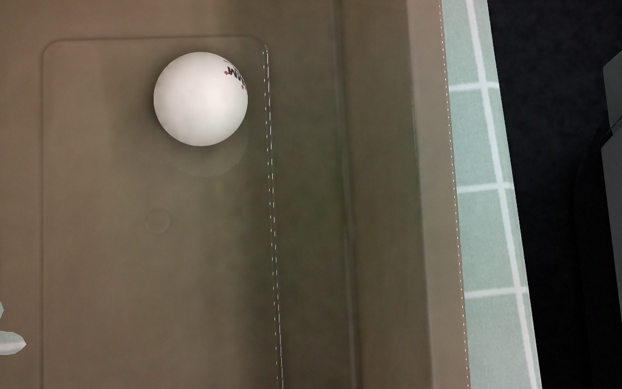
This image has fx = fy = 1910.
Prompt: How far apart are the white table tennis ball seen at 187,99 and point 138,96 in real space, point to point?
Response: ~1.8 in

Prompt: Depth of the white table tennis ball seen at 187,99 from the viewer?
Response: ~31.3 in

Prompt: What's the extra depth of point 570,289 beyond point 268,202?
Response: ~30.0 in

Prompt: need distance point 260,181 to point 399,95
Response: ~3.6 in

Prompt: Depth order question: does point 574,216 come after point 138,96 going away from the camera? Write 1 for yes and 0 for no.
Response: 1

Prompt: How far does the camera sit from point 30,111?
Response: ~32.8 in

Prompt: Work out how far point 260,181 is from the camera's viewpoint.
Response: ~32.5 in

Prompt: How far is point 399,95 from where the picture was taken?
Response: ~30.1 in

